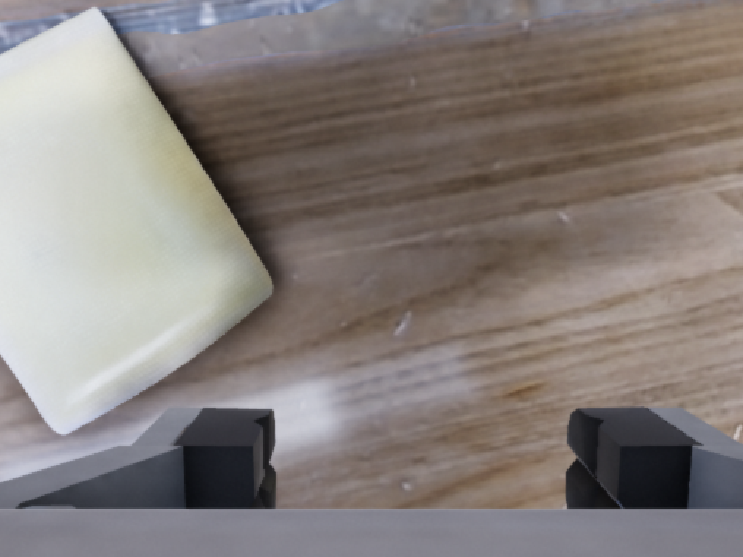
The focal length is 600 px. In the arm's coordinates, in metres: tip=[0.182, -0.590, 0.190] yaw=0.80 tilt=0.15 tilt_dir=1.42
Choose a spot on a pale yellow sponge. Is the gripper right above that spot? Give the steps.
Pale yellow sponge: at (60, 183)
Going straight down, the gripper lands at: (346, 349)
Error right in the image ≈ -0.083 m
Error up in the image ≈ 0.051 m
Image right, in the arm's axes = (cos(yaw), sin(yaw)) = (cos(0.80), sin(0.80)) = (0.697, 0.717)
Image up, in the arm's axes = (-sin(yaw), cos(yaw)) = (-0.717, 0.697)
Move = error right * image right + error up * image up = -0.083 * (0.697, 0.717) + 0.051 * (-0.717, 0.697) = (-0.094, -0.024) m
Goal = tip + move = (0.182, -0.590) + (-0.094, -0.024) = (0.088, -0.614) m
Length of the move = sqrt((-0.094)^2 + (-0.024)^2) = 0.097 m
Lined up (within 0.02 m)? 0.097 >= 0.02, so no
